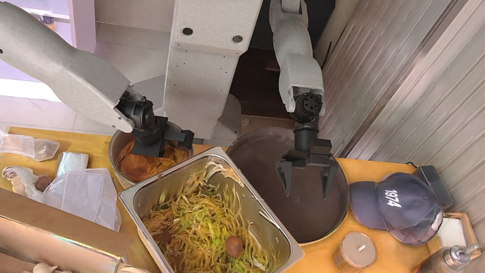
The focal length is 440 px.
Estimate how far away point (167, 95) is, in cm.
129.0
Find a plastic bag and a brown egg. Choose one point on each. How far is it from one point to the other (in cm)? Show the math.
Plastic bag: pixel (43, 149), depth ≈ 105.4 cm
Brown egg: pixel (231, 241), depth ≈ 99.6 cm
Difference across the image ≈ 49.9 cm
Depth difference = 105.4 - 99.6 = 5.8 cm
Distance = √(difference across the image² + depth difference²) = √(49.9² + 5.8²) = 50.2 cm
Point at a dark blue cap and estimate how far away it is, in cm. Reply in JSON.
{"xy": [421, 219], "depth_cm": 113.1}
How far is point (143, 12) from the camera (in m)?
2.420
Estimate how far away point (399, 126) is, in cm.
158.3
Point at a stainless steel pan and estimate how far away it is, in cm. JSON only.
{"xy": [160, 188], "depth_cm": 98.6}
